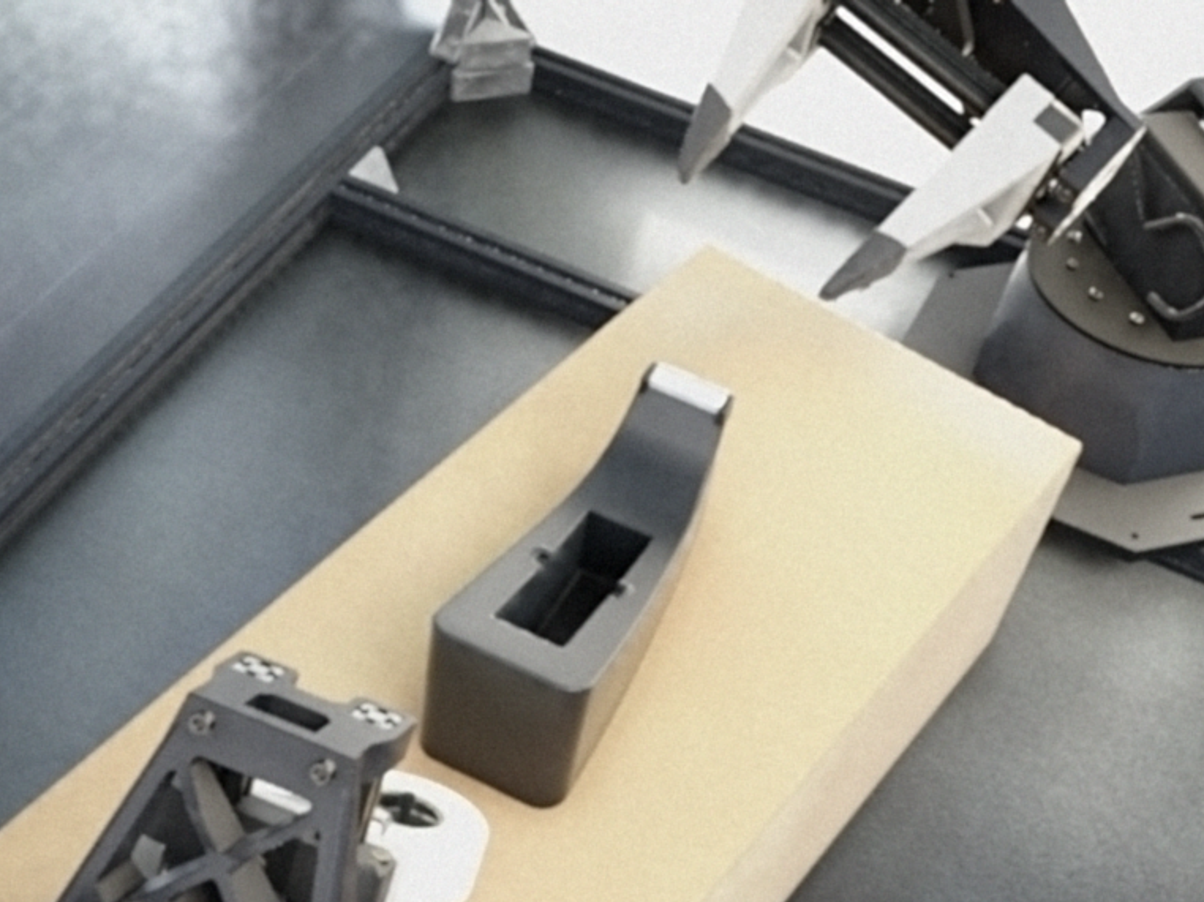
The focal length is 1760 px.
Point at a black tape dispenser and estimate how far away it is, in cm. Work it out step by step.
Position in the image: (572, 624)
Endpoints: (467, 777), (672, 368)
Size in the image = sqrt((672 - 467)^2 + (777 - 368)^2) = 457 px
Actual size: about 16.2 cm
Distance = focal length * actual size / size in the image = 1760 * 16.2 / 457 = 62.4 cm
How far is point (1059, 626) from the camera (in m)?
0.82
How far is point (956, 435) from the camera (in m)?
0.71
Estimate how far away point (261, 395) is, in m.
0.87
